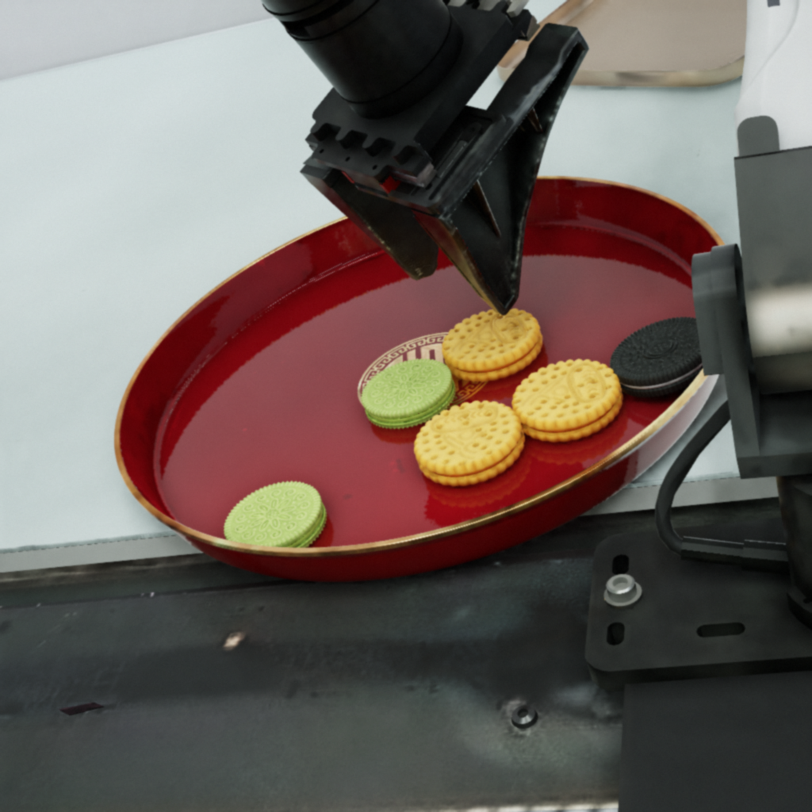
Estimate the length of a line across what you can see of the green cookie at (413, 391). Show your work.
Physical size ≈ 4.3 cm
Edges: (364, 408), (452, 379)
Size in pixels = √((452 - 364)² + (408 - 379)²) = 93 px
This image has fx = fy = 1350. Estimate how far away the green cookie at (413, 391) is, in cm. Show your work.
Depth = focal length × physical size / size in pixels = 1350 × 4.3 / 93 = 62.4 cm
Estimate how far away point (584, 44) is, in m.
0.56
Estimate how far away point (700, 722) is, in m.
0.43
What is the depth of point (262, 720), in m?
0.50
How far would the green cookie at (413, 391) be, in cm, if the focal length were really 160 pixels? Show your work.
Depth = focal length × physical size / size in pixels = 160 × 4.3 / 93 = 7.4 cm
